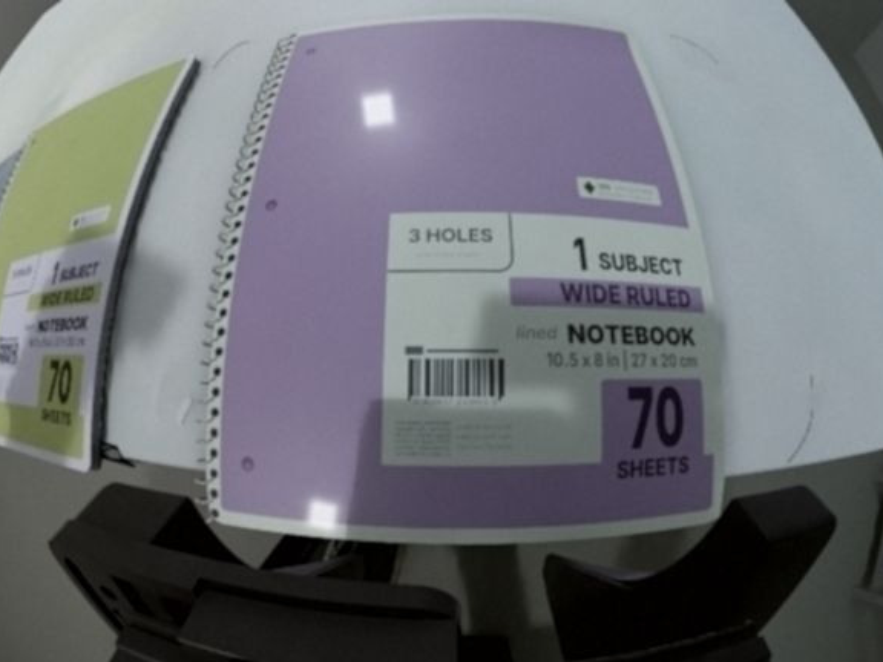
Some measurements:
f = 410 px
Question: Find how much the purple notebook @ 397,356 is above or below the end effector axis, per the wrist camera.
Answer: Up 7.8 cm

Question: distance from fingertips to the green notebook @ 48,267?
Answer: 27.5 cm

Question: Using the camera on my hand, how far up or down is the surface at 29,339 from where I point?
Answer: Up 8.5 cm

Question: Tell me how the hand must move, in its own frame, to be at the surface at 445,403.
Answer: Left 0.5 cm, up 6.5 cm and forward 1.6 cm

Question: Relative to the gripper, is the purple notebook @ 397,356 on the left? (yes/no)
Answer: Yes

